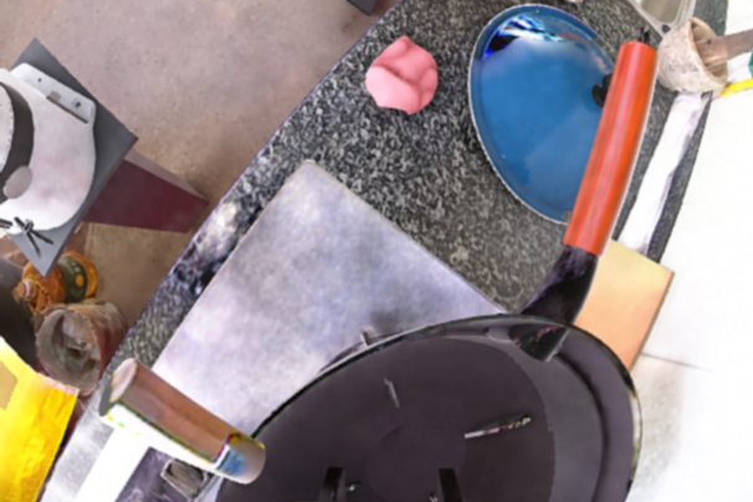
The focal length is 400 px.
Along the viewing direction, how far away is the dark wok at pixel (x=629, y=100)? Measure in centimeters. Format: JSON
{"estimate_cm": 22.6}
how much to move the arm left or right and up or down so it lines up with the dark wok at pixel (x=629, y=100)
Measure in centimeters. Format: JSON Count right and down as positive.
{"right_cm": 15.3, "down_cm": -19.8}
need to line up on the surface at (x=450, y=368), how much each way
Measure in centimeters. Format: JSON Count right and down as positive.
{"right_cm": 4.2, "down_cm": -1.4}
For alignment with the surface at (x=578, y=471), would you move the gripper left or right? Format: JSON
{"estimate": "right"}
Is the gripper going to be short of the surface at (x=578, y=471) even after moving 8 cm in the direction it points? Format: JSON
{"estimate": true}
